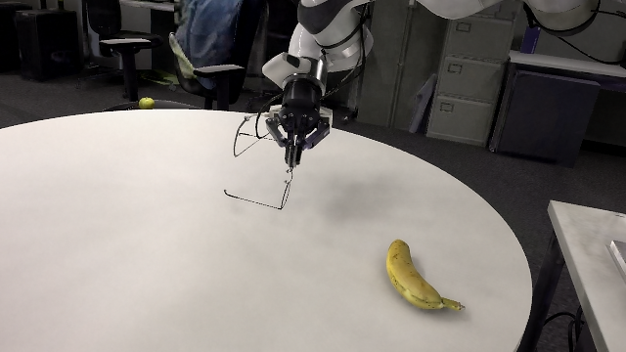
What distance separates the spot at 52,254 from the banana seen at 399,259? Use inches.
approximately 20.6 inches
depth of the spot at 118,124 relative to the spot at 449,270, how much more
Use inches.
approximately 19.0 inches
How far is the banana seen at 399,259 from me, looking through this camera? Use inches.
approximately 30.7 inches
